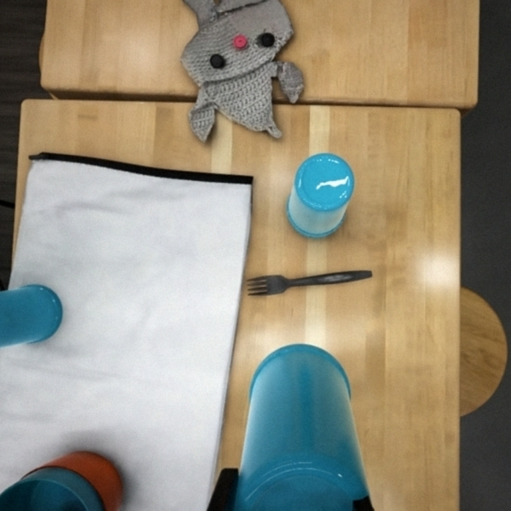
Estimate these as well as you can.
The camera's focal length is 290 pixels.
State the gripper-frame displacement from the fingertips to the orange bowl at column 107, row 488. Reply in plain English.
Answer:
Travel 216 mm to the left, 160 mm down and 221 mm forward.
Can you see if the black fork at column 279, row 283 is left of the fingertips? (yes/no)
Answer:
Yes
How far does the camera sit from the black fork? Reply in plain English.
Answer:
It's about 389 mm away.
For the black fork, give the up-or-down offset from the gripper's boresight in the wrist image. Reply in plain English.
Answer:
You need 76 mm up.
